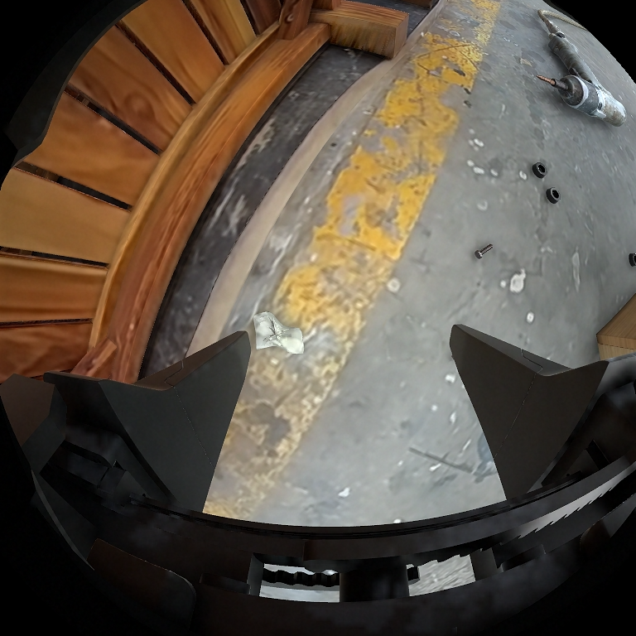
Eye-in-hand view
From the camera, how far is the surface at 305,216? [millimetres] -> 203
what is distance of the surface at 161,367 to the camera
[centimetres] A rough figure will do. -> 22
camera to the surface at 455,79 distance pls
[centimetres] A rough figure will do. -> 18
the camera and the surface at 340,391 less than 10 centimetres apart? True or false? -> False
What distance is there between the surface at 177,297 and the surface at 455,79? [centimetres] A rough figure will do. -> 35
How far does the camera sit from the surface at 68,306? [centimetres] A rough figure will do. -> 15
